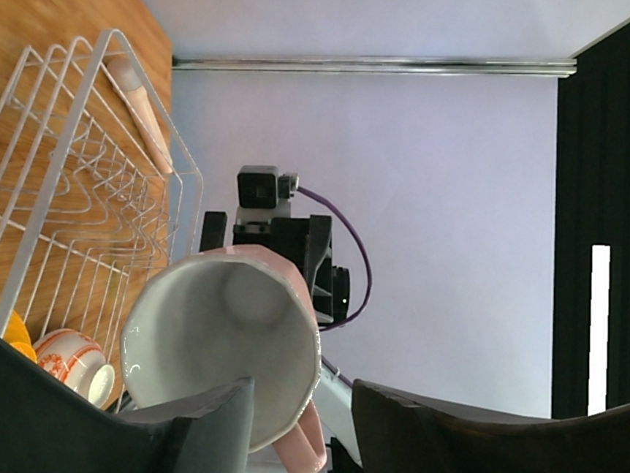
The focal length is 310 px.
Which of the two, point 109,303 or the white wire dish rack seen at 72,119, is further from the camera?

I'd go with point 109,303.

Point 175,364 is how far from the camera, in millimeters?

158 millimeters or so.

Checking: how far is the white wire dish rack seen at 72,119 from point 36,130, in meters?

Close to 0.147 meters.

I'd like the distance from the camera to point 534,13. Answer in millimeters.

Somewhere near 610 millimeters.

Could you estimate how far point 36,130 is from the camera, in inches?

Looks like 12.8 inches.

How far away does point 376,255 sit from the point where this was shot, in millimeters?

I'd estimate 785 millimeters.

